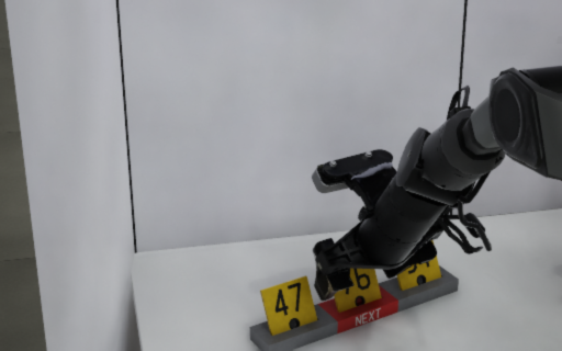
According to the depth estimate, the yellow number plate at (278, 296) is 1.121 m from the camera.
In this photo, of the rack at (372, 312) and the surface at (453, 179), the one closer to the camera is the surface at (453, 179).
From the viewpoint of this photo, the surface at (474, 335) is 1.143 m away.
